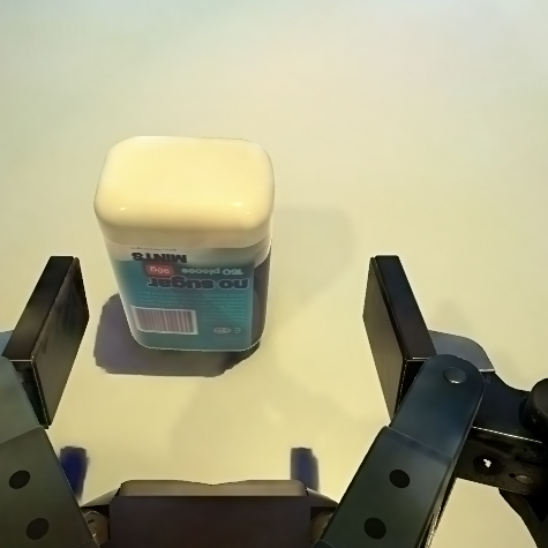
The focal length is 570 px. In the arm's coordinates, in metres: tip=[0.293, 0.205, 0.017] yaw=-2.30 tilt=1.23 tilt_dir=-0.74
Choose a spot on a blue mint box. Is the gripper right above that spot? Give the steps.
Blue mint box: at (173, 283)
Where the gripper would land: (229, 399)
Gap right in the picture ≈ -0.019 m
Gap up in the picture ≈ 0.019 m
Picture right, in the arm's axes = (cos(yaw), sin(yaw)) = (cos(-2.30), sin(-2.30)) = (-0.666, -0.746)
Picture up, in the arm's axes = (-sin(yaw), cos(yaw)) = (0.746, -0.666)
Move = gap right · picture right + gap up · picture up = -0.019 · (-0.666, -0.746) + 0.019 · (0.746, -0.666) = (0.027, 0.002) m
Target = tip + move = (0.293, 0.205) + (0.027, 0.002) = (0.320, 0.207) m
Length of the move = √(0.027² + 0.002²) = 0.027 m
Lined up (within 0.02 m)? 0.027 ≥ 0.02, so no
